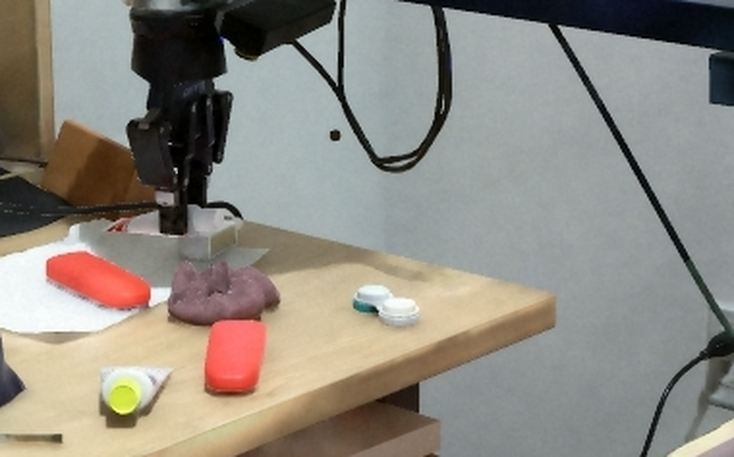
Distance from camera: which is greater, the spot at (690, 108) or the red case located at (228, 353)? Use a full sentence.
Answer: Of the spot at (690, 108) and the red case located at (228, 353), the camera is farther from the spot at (690, 108).
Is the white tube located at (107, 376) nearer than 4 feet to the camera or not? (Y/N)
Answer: N
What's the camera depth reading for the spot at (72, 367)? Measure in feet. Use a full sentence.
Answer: The spot at (72, 367) is at a depth of 6.2 feet.
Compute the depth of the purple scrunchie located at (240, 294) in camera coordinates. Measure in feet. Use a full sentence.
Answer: In camera coordinates, the purple scrunchie located at (240, 294) has a depth of 6.5 feet.
